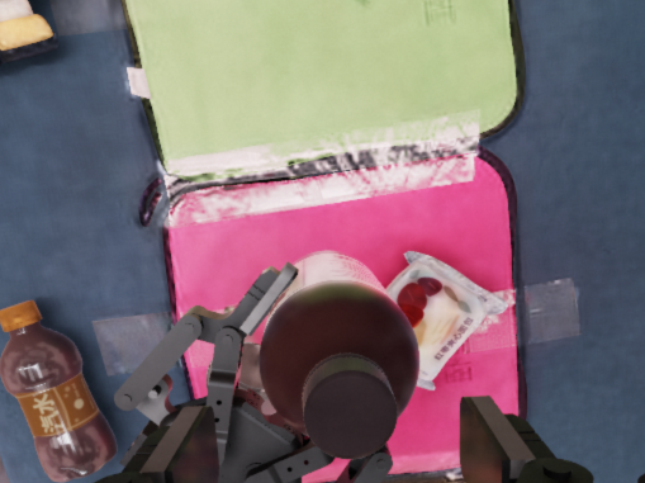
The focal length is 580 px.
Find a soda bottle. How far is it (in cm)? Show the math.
Pixel: (51, 392)
Edge pixels: (21, 327), (91, 473)
Apparent size = √((91 − 21)² + (473 − 327)²) = 162 px
True size ≈ 13.6 cm
Depth = focal length × true size / apparent size = 580 × 13.6 / 162 = 48.7 cm
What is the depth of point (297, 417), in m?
0.216
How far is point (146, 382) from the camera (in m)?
0.277
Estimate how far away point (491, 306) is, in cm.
48.7
